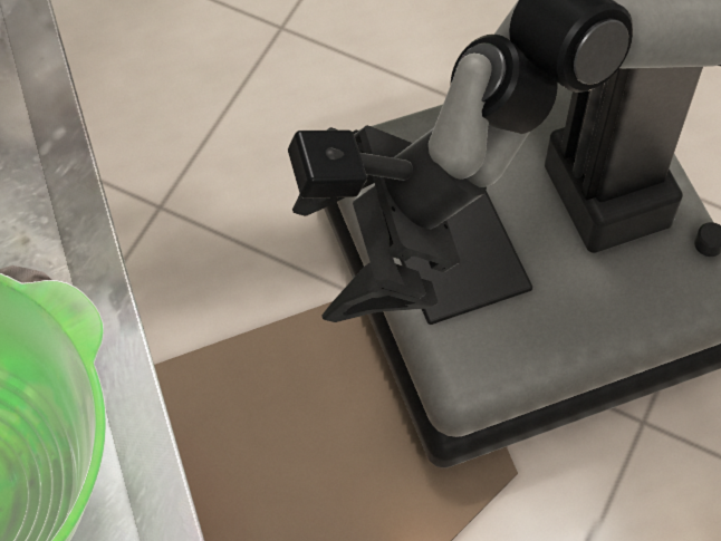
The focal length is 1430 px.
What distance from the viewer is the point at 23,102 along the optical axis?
1.132 m

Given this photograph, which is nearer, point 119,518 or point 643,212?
point 119,518

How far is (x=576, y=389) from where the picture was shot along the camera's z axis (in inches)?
73.26

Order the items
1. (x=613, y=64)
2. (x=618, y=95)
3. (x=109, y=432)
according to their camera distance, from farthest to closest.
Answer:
(x=618, y=95), (x=109, y=432), (x=613, y=64)

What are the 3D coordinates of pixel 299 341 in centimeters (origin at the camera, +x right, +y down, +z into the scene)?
(-8.7, 10.2, 205.7)

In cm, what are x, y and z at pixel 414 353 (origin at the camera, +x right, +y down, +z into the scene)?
(7.0, 10.7, 186.3)

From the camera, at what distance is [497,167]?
970 mm

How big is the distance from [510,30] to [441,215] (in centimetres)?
13.6

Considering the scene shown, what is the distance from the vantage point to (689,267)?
1.905 metres

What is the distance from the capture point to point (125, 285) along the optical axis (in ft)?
3.430

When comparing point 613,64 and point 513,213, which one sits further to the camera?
point 513,213

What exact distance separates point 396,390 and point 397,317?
0.169m

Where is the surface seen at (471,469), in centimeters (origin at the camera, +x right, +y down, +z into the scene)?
(15.2, 27.1, 196.4)

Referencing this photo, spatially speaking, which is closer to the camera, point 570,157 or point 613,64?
point 613,64

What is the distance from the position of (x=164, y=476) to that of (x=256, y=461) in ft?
3.284

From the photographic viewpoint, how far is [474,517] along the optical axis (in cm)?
193.5

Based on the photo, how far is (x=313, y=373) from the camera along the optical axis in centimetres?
203.4

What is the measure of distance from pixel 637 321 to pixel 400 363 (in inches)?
12.73

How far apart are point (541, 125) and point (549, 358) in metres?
0.363

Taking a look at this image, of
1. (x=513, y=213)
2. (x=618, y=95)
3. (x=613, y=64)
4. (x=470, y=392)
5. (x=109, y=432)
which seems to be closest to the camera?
(x=613, y=64)

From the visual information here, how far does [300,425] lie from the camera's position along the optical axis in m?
1.996

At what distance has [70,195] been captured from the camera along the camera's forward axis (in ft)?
3.567

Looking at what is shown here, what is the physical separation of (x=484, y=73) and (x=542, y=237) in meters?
1.013
